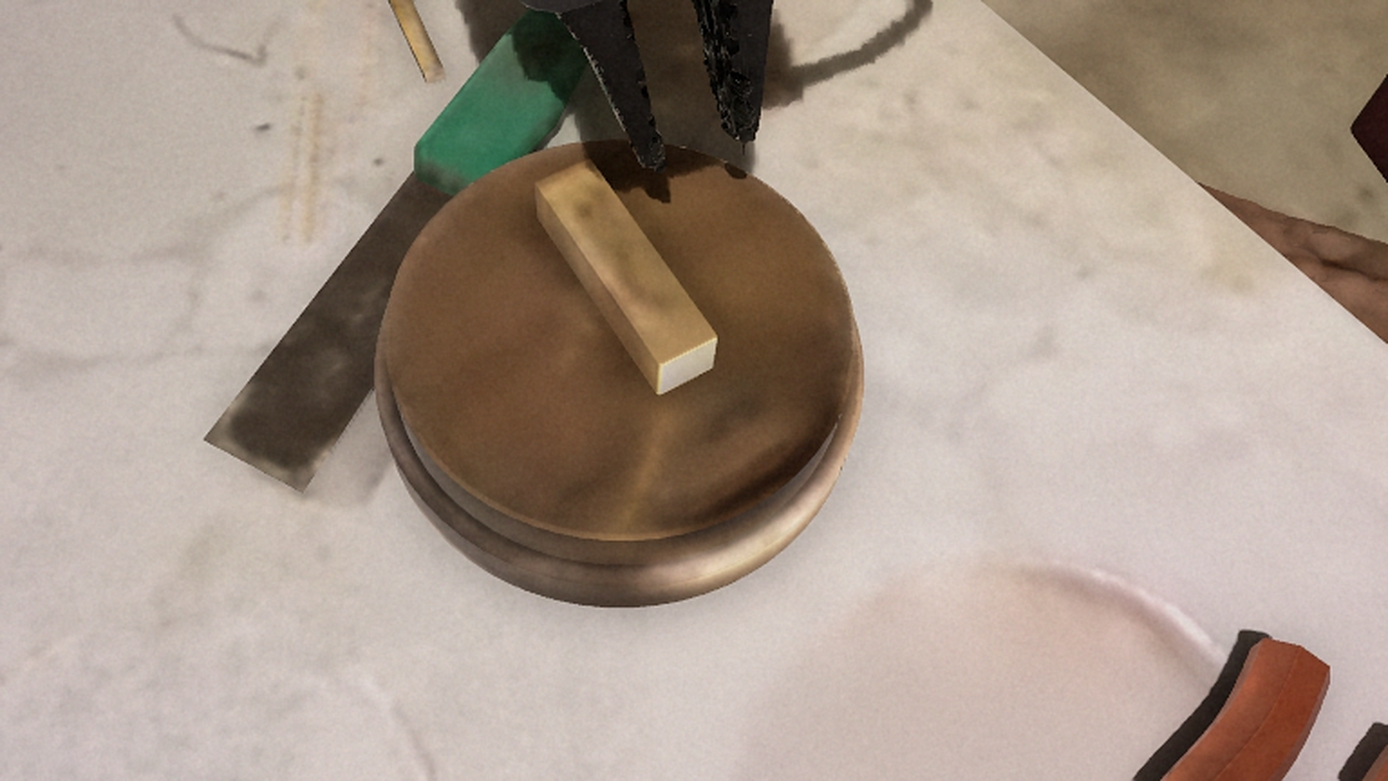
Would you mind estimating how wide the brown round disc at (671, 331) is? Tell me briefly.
I'd estimate 10.9 cm.

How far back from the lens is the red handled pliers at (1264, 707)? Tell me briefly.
25.9 cm, roughly.

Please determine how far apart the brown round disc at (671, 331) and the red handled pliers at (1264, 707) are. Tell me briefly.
I'd say 14.8 cm.

